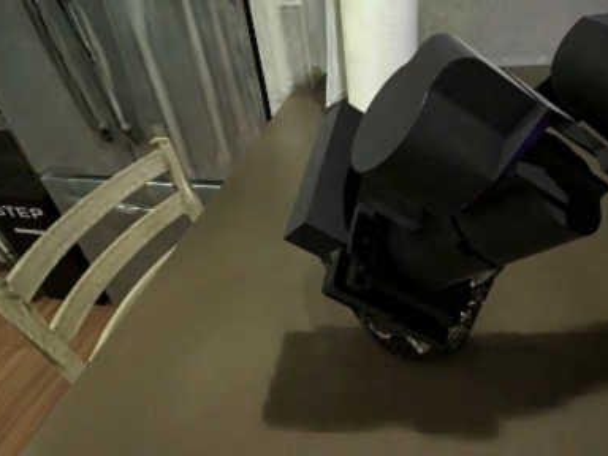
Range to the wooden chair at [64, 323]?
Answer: ~69.2 centimetres
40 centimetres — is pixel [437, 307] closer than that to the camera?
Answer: yes
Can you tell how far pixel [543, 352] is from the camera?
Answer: ~43.4 centimetres
